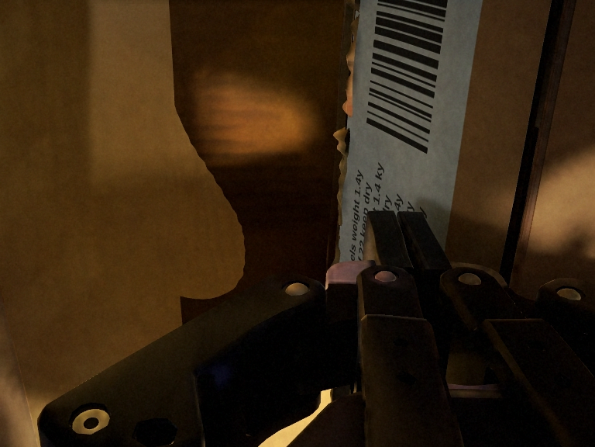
Report the point-to-point distance between the surface at (x=305, y=233) and the surface at (x=393, y=341). Reply in plain English.
Measured point to point, the surface at (x=305, y=233) and the surface at (x=393, y=341) are 213 mm apart.

what depth is the surface at (x=393, y=341) at
Reply in plain English.
The surface at (x=393, y=341) is at a depth of 98 mm.

Which has the larger distance to the camera, the surface at (x=85, y=400) or the surface at (x=455, y=270)? Reply in plain English.
In terms of distance to the camera, between the surface at (x=85, y=400) and the surface at (x=455, y=270) the larger belongs to the surface at (x=455, y=270).

The surface at (x=108, y=388) is how far from the camera? Reply in plain English.
The camera is separated from the surface at (x=108, y=388) by 92 mm.

